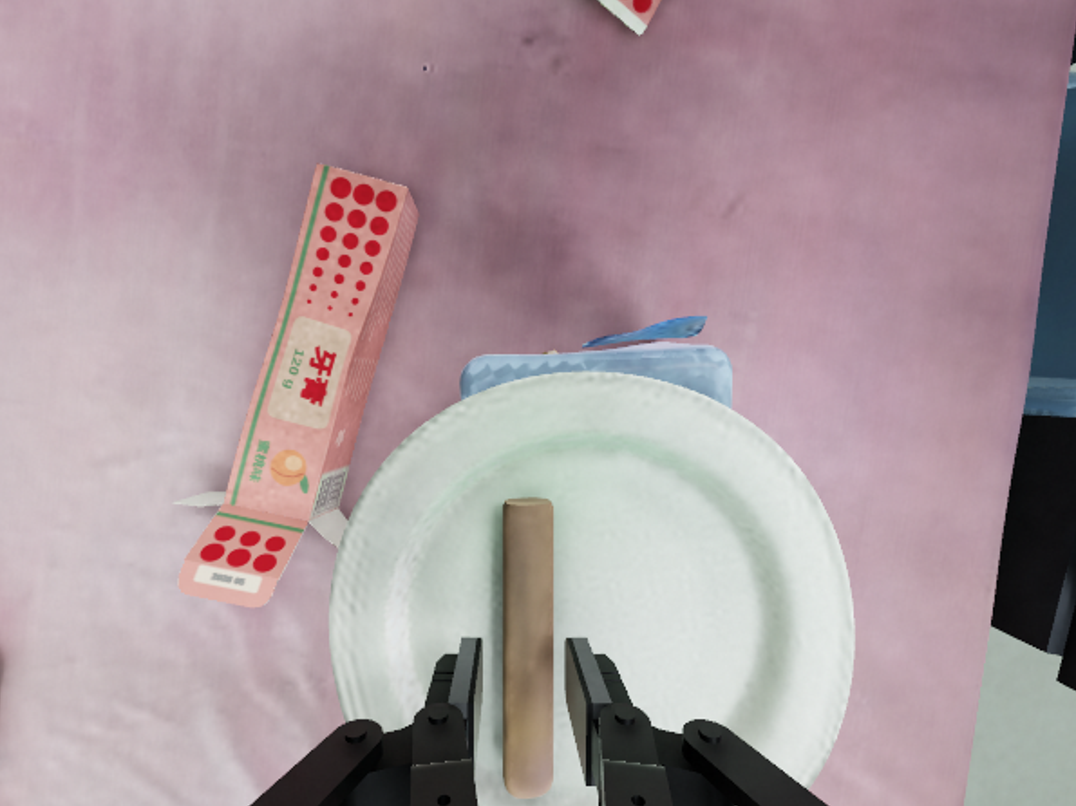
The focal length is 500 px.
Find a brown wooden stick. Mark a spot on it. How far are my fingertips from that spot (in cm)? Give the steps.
Where the fingertips would meet: pixel (524, 677), depth ≈ 15.9 cm
Brown wooden stick: pixel (538, 618), depth ≈ 17.0 cm
Forward = object depth - fingertip depth = 17.0 - 15.9 = 1.1 cm
Right of the fingertips ≈ 0.5 cm
Down from the fingertips ≈ -1.4 cm
Straight-line distance = sqrt(forward^2 + right^2 + down^2) = sqrt(1.1^2 + 0.5^2 + (-1.4)^2) = 1.8 cm
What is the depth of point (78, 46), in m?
0.276
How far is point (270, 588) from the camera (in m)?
0.227
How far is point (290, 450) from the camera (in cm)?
25.2
